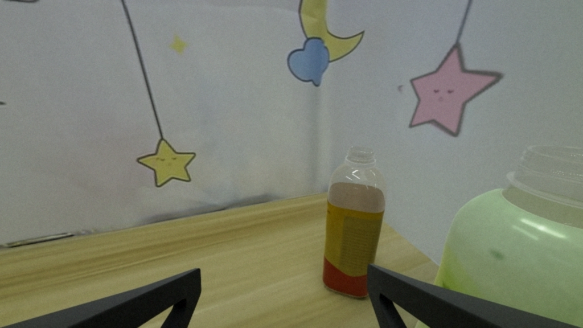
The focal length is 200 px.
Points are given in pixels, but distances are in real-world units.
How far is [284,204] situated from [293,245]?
0.379 ft

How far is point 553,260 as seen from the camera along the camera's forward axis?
0.082 m

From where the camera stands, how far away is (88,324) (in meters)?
0.049

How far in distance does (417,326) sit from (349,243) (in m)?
0.078

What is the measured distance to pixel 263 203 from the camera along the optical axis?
1.373ft

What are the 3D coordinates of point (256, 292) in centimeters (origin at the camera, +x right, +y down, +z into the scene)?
(-4.2, 15.4, 23.8)

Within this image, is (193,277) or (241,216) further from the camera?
(241,216)

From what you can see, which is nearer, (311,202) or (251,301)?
(251,301)

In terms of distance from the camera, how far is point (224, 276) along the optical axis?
0.259 metres

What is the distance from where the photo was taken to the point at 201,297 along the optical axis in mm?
233

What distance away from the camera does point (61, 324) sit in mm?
46

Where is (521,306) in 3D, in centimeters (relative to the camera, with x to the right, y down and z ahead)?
(10.4, 6.4, 9.0)

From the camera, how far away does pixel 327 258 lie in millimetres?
222

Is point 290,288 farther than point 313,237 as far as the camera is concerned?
No

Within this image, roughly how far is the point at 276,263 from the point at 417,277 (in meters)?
0.183

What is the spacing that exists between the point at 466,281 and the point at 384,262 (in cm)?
18.8

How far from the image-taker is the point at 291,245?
1.013 ft
